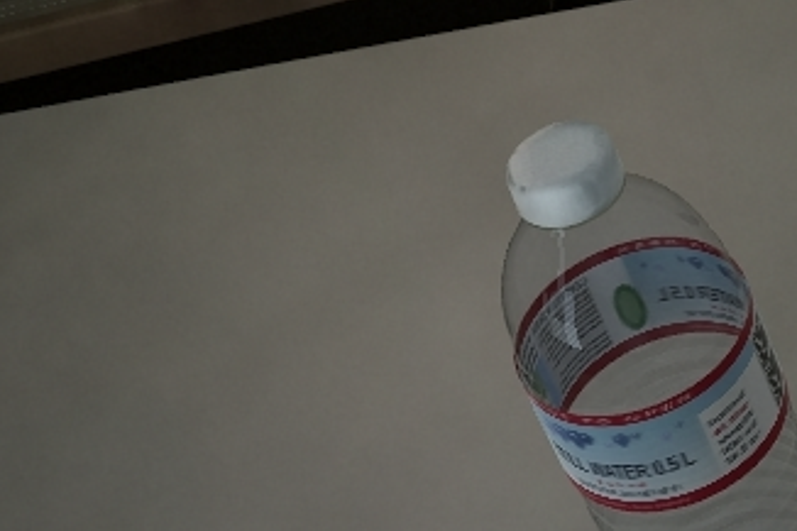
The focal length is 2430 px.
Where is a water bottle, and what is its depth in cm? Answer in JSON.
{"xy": [693, 356], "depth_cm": 60.5}
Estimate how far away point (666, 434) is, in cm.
61.1
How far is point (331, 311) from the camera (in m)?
0.895
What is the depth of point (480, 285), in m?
0.880
